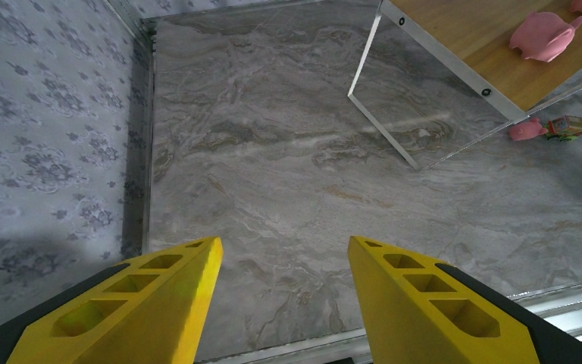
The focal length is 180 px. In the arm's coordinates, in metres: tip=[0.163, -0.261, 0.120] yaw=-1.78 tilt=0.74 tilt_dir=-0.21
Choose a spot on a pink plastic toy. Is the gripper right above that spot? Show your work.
Pink plastic toy: pixel (542, 26)
Going straight down, the gripper lands at: (290, 235)
Gap right in the picture ~ 0.244 m
Gap up in the picture ~ 0.192 m
Picture right, in the arm's axes = (cos(yaw), sin(yaw)) = (cos(-1.78), sin(-1.78)) = (-0.208, -0.978)
Picture up, in the arm's axes = (-sin(yaw), cos(yaw)) = (0.978, -0.208)
Move = gap right * picture right + gap up * picture up = 0.244 * (-0.208, -0.978) + 0.192 * (0.978, -0.208) = (0.137, -0.279) m
Goal = tip + move = (0.163, -0.261) + (0.137, -0.279) = (0.300, -0.540) m
Distance to move = sqrt(0.137**2 + (-0.279)**2) = 0.311 m
Lined up (within 0.02 m)? 0.311 >= 0.02, so no
